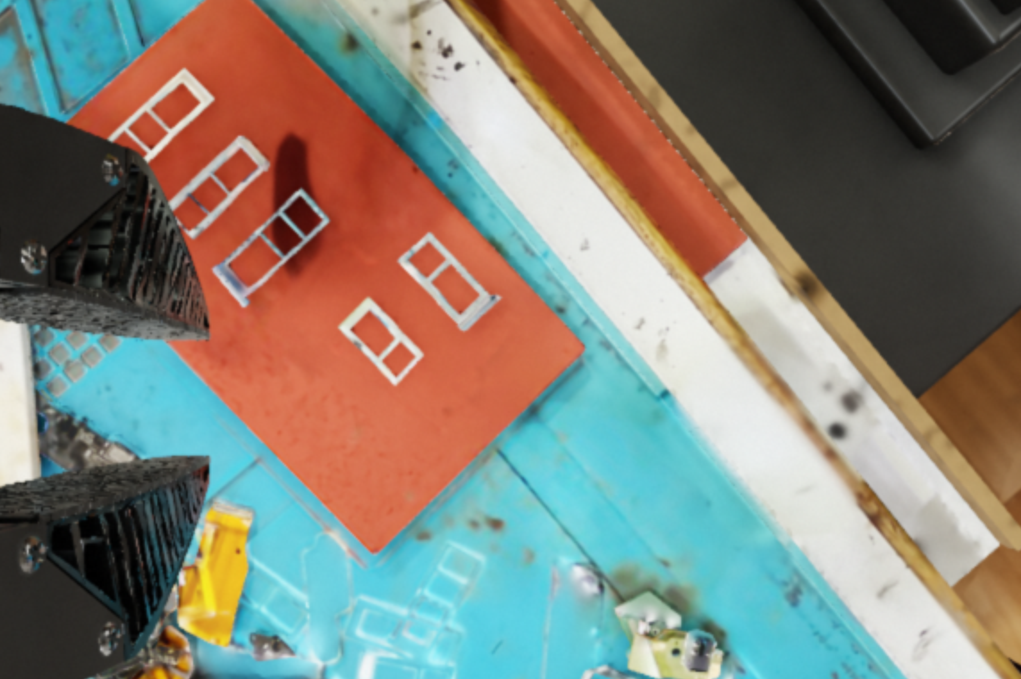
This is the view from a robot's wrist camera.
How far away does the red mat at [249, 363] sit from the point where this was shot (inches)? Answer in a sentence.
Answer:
In camera coordinates, the red mat at [249, 363] has a depth of 12.6 inches.
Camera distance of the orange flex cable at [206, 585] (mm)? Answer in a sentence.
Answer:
The estimated depth of the orange flex cable at [206, 585] from the camera is 324 millimeters.
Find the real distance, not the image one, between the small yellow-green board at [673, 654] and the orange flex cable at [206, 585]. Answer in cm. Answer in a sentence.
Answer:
The orange flex cable at [206, 585] lies at a distance from the small yellow-green board at [673, 654] of about 16.3 centimeters.
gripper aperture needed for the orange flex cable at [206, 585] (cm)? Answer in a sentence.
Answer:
The real-world width of the orange flex cable at [206, 585] is close to 2.0 centimeters.
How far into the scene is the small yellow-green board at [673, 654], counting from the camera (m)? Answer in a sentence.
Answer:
The small yellow-green board at [673, 654] is at a depth of 0.329 meters.
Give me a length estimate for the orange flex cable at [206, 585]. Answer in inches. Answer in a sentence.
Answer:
The longest measurement of the orange flex cable at [206, 585] is around 1.8 inches.
